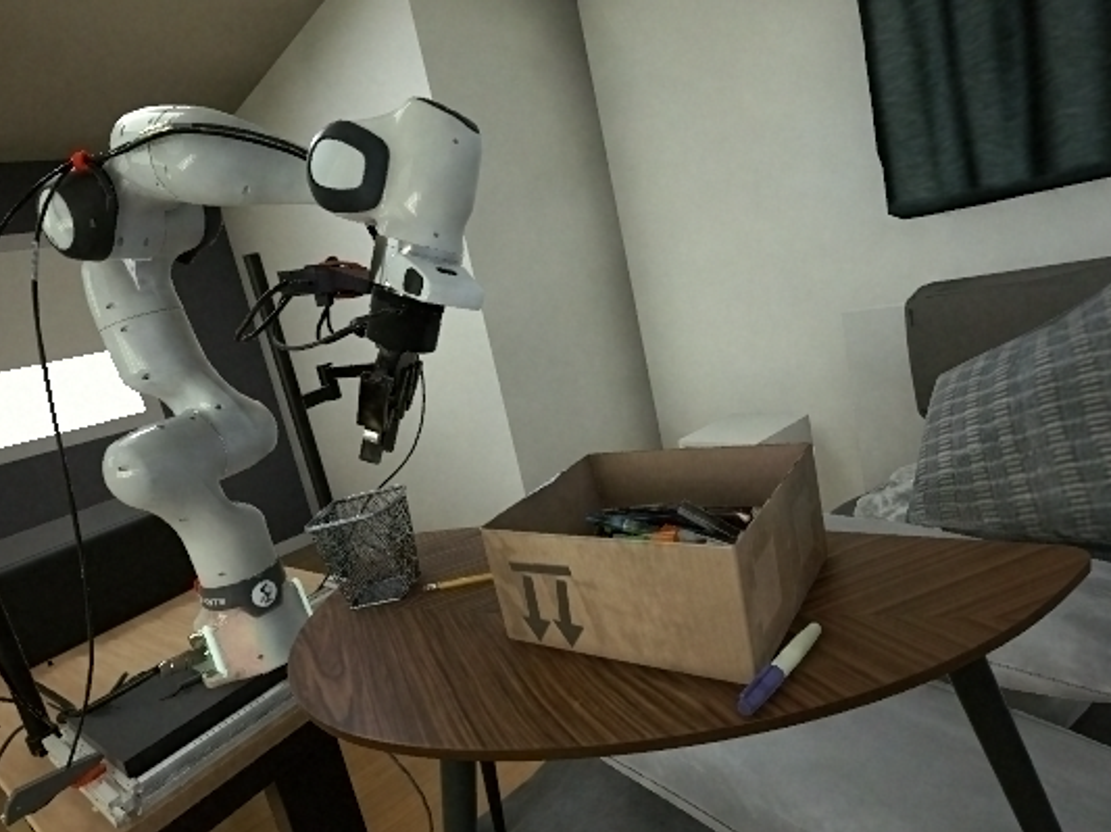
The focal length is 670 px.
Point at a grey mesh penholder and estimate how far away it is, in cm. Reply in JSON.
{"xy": [392, 591], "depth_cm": 73.3}
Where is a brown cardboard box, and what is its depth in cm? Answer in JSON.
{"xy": [786, 549], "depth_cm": 51.1}
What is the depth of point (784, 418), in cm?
231.0
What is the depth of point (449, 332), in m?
2.453
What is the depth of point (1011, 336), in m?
1.581
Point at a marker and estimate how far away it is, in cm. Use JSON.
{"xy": [780, 670], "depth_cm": 44.8}
